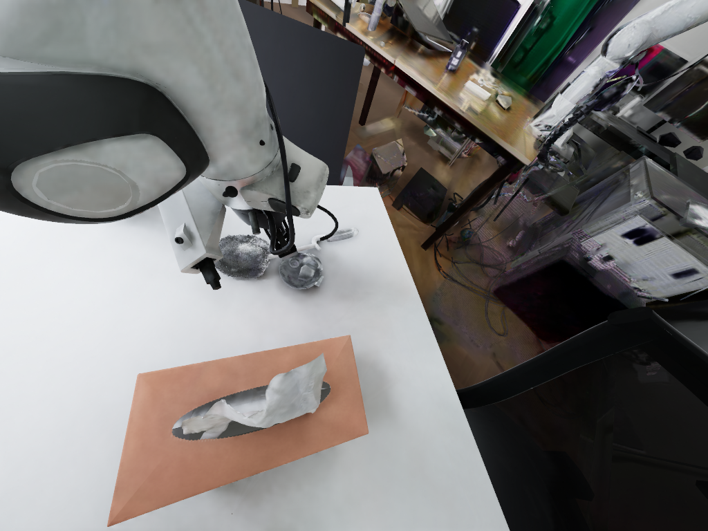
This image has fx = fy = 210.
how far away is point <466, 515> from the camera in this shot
34 cm.
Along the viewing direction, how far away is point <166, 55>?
Roughly 11 cm from the viewpoint.
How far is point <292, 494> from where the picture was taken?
Somewhere near 29 cm.
